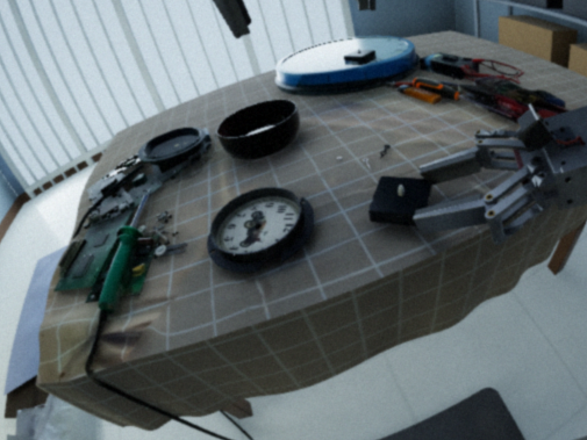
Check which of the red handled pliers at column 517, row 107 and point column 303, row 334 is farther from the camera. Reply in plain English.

The red handled pliers at column 517, row 107.

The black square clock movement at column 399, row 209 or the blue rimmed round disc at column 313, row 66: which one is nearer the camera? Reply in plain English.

Closer: the black square clock movement

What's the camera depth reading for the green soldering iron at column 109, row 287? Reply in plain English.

The camera is 0.312m from the green soldering iron at column 109, row 287.

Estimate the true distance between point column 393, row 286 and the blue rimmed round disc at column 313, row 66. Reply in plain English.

Roughly 0.537m.

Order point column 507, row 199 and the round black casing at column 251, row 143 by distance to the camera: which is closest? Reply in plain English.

Point column 507, row 199 is in front.

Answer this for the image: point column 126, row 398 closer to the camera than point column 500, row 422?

yes

